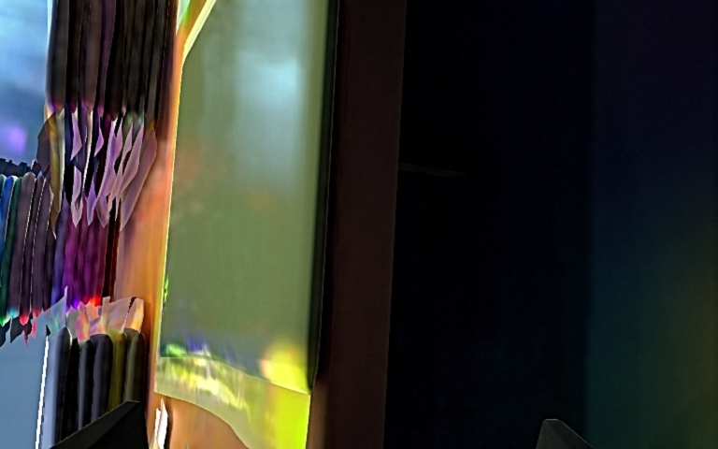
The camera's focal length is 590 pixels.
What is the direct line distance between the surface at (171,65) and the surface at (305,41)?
0.444 m
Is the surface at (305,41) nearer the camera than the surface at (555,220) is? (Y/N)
Y
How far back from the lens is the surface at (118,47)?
0.689 m
